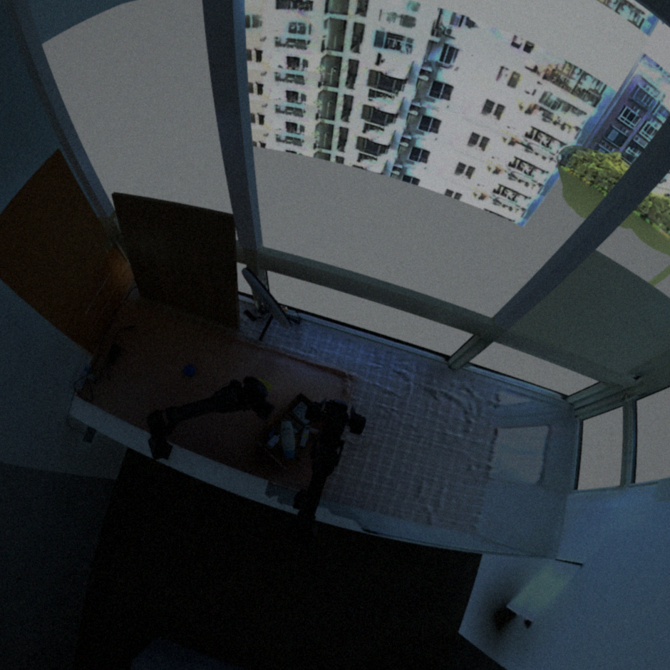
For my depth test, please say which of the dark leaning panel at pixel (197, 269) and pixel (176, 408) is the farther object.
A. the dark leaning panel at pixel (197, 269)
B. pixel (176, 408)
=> A. the dark leaning panel at pixel (197, 269)
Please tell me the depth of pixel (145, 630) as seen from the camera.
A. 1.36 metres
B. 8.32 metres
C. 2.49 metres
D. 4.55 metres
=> A. 1.36 metres
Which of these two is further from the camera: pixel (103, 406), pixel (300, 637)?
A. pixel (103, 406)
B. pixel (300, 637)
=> B. pixel (300, 637)
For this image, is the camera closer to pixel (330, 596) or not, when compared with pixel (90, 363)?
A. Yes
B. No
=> B. No
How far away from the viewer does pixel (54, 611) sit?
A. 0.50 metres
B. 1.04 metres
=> B. 1.04 metres
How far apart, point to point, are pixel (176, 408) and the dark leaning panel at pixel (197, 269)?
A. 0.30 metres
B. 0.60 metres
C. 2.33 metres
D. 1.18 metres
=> B. 0.60 metres
